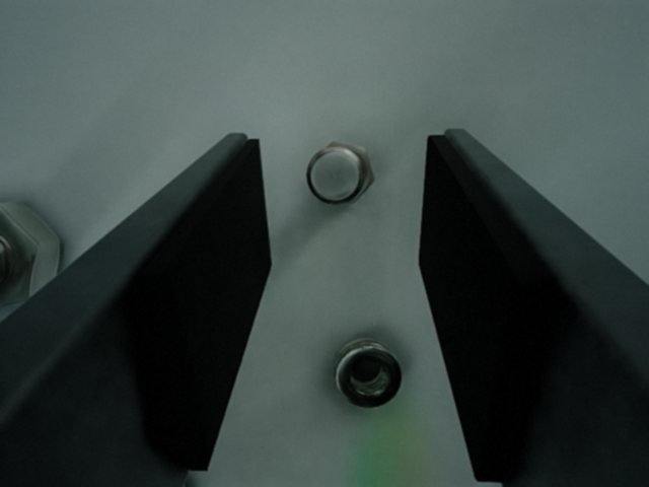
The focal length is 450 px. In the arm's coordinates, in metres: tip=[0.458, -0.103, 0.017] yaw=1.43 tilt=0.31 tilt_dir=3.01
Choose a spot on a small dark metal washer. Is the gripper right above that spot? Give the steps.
Small dark metal washer: at (379, 353)
Going straight down, the gripper lands at: (347, 194)
Gap right in the picture ≈ 0.009 m
Gap up in the picture ≈ -0.046 m
Picture right, in the arm's axes = (cos(yaw), sin(yaw)) = (cos(1.43), sin(1.43)) = (0.140, 0.990)
Picture up, in the arm's axes = (-sin(yaw), cos(yaw)) = (-0.990, 0.140)
Move = gap right · picture right + gap up · picture up = 0.009 · (0.140, 0.990) + (-0.046) · (-0.990, 0.140) = (0.047, 0.002) m
Target = tip + move = (0.458, -0.103) + (0.047, 0.002) = (0.505, -0.101) m
Length of the move = √(0.047² + 0.002²) = 0.047 m
Lined up (within 0.02 m)? 0.047 ≥ 0.02, so no
